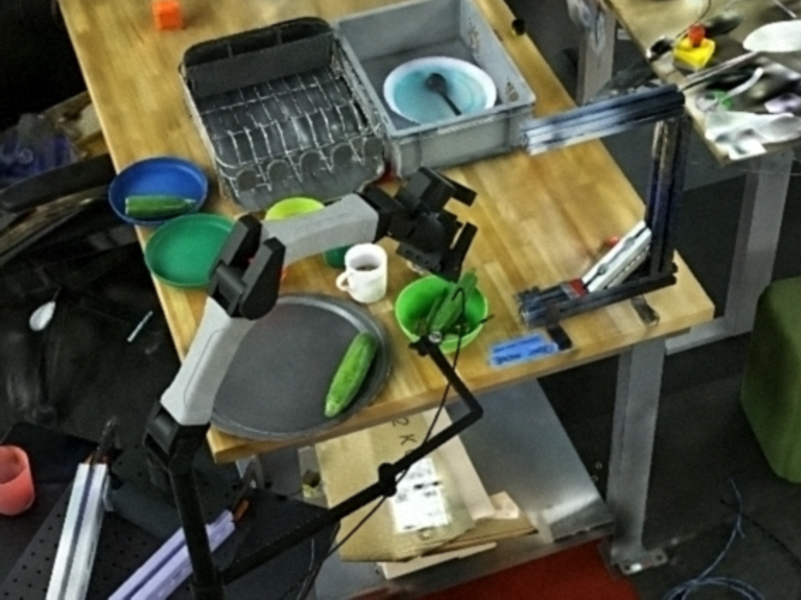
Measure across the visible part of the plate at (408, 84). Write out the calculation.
Physical size: about 22.4 cm
Edge pixels: (385, 100), (487, 74)
Size in pixels = sqrt((487 - 385)^2 + (100 - 74)^2) = 105 px
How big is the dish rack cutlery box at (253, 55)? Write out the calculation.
Physical size: about 30.0 cm
Edge pixels: (185, 73), (333, 36)
Size in pixels = sqrt((333 - 185)^2 + (73 - 36)^2) = 153 px
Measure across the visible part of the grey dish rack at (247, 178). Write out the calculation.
Physical size: about 33.3 cm
Edge pixels: (199, 134), (364, 90)
Size in pixels = sqrt((364 - 199)^2 + (134 - 90)^2) = 171 px
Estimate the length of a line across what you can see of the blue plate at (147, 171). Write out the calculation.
Physical size: about 18.4 cm
Edge pixels: (113, 208), (203, 173)
Size in pixels = sqrt((203 - 113)^2 + (208 - 173)^2) = 97 px
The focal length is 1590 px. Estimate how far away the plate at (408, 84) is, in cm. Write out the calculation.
Depth = focal length * physical size / size in pixels = 1590 * 22.4 / 105 = 339.2 cm
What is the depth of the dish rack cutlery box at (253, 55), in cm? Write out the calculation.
Depth = focal length * physical size / size in pixels = 1590 * 30.0 / 153 = 311.8 cm
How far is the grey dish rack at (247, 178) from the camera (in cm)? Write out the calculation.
Depth = focal length * physical size / size in pixels = 1590 * 33.3 / 171 = 309.6 cm
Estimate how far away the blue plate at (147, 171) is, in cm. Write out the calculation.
Depth = focal length * physical size / size in pixels = 1590 * 18.4 / 97 = 301.6 cm
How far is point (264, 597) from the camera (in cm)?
240.1
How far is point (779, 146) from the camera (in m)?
3.142
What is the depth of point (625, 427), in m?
3.008
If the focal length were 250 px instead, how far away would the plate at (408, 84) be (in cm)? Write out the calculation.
Depth = focal length * physical size / size in pixels = 250 * 22.4 / 105 = 53.3 cm
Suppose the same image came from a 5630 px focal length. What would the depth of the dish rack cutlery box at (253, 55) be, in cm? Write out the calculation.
Depth = focal length * physical size / size in pixels = 5630 * 30.0 / 153 = 1103.9 cm
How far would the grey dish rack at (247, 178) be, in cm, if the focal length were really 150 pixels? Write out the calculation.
Depth = focal length * physical size / size in pixels = 150 * 33.3 / 171 = 29.2 cm
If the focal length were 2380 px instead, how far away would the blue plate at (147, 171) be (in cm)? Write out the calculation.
Depth = focal length * physical size / size in pixels = 2380 * 18.4 / 97 = 451.5 cm
